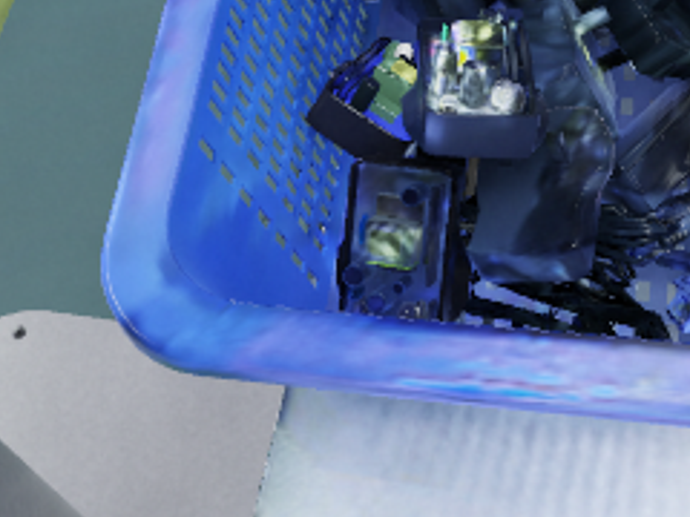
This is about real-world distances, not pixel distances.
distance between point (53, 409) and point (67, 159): 63cm
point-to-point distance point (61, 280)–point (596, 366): 120cm
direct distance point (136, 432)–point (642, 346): 67cm
